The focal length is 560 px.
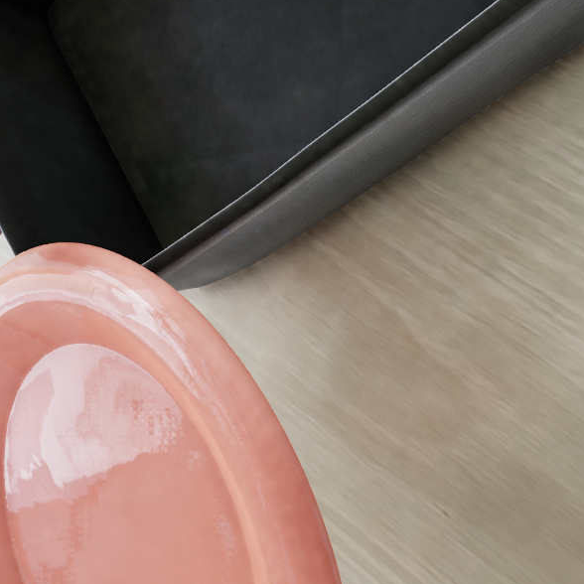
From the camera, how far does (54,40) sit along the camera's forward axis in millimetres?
217

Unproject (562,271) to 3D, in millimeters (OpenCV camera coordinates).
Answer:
(78, -8, 159)

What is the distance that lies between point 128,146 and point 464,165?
0.413ft

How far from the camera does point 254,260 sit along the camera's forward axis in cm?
19.8

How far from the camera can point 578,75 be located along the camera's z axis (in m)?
0.147

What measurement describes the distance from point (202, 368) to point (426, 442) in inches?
4.35

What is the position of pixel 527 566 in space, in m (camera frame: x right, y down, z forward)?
(0.071, 0.079, 0.180)

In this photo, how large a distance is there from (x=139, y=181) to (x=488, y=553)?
6.80 inches

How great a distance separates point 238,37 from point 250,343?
0.109 meters

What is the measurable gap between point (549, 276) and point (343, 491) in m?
0.101

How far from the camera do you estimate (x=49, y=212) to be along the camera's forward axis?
6.97 inches

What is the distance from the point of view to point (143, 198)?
213mm

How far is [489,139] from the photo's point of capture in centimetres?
16.1

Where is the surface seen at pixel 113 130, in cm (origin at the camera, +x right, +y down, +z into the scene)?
(-7.0, -6.5, 21.4)

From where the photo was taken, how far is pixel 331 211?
18.2 centimetres

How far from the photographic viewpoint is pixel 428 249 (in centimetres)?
17.5

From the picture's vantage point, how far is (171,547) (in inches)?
4.95
